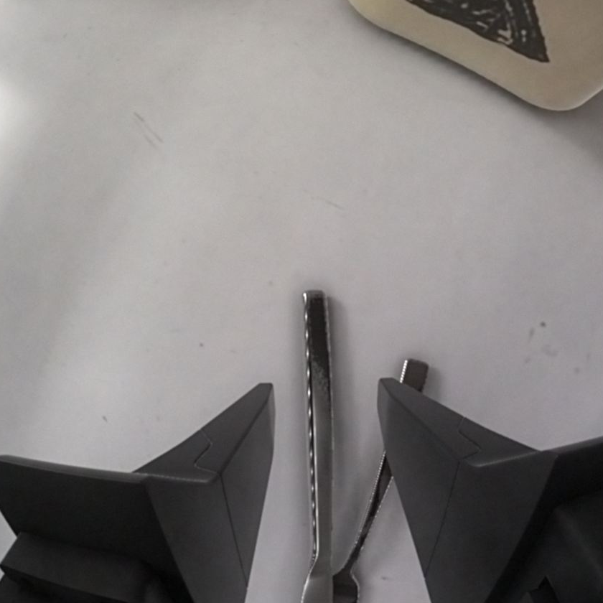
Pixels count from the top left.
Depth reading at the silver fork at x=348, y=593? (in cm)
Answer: Roughly 14.3 cm.
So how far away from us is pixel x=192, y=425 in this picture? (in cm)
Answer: Roughly 15.4 cm.
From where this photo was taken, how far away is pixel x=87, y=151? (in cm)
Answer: Roughly 16.4 cm.
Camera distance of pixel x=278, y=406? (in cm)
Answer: Roughly 15.4 cm.
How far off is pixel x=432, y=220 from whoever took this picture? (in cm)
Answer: Roughly 15.9 cm.
